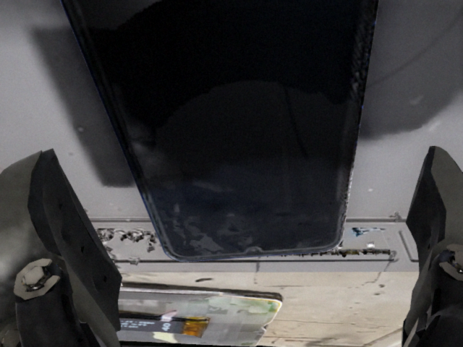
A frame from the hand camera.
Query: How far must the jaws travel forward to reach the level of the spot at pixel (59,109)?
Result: Still 1.0 centimetres.
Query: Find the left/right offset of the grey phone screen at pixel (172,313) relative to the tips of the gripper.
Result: It's 4.0 centimetres left.
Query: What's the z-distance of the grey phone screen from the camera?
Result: 23.2 centimetres, roughly.
